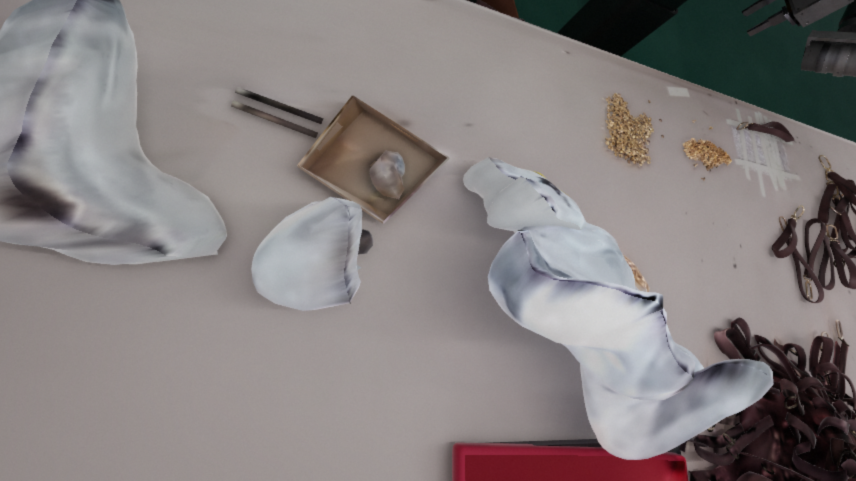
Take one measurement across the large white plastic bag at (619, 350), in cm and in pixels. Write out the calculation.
Real size ≈ 35.0 cm
Edges: (499, 251), (710, 426)
Size in pixels = √((710 - 499)² + (426 - 251)²) = 274 px
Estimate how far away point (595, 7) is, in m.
1.381
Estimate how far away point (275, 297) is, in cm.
47.4
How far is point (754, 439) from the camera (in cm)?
77.7
